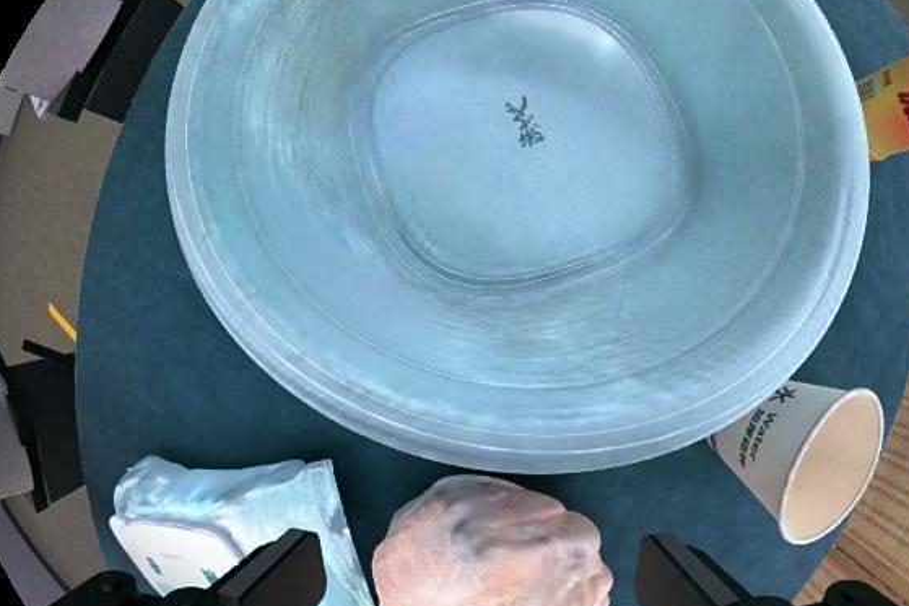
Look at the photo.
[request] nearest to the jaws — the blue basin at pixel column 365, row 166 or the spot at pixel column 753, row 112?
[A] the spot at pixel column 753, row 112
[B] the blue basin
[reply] B
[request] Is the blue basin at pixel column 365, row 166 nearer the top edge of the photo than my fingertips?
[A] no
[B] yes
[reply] B
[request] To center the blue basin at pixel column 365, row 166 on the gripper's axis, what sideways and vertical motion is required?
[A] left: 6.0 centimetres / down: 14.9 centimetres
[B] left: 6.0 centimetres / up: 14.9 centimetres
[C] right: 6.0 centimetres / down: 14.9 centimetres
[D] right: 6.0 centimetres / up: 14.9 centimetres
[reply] B
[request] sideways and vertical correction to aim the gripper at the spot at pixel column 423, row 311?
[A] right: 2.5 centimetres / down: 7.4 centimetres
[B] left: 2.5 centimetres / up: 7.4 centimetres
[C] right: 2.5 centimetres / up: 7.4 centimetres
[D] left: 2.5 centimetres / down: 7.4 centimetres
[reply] B
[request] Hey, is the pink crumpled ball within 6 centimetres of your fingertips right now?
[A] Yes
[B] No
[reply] A
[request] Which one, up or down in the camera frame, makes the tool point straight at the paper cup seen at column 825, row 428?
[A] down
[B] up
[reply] B
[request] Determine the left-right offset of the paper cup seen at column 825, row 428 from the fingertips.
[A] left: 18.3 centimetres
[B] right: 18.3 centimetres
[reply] B
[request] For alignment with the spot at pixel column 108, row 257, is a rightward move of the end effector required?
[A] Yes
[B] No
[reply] B
